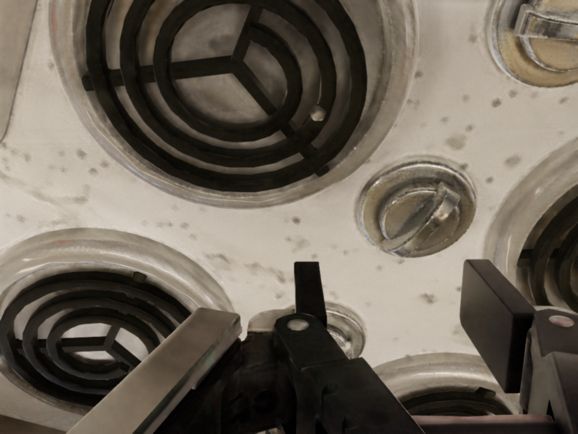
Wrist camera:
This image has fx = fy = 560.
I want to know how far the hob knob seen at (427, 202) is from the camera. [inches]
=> That's 9.4 inches.
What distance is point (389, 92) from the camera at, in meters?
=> 0.209 meters from the camera.
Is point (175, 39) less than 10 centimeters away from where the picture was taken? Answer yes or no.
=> No.
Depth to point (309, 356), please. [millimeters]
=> Looks like 109 millimeters.
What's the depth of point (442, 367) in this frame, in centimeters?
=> The depth is 30.5 centimeters.
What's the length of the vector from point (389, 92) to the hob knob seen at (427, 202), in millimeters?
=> Roughly 54 millimeters.
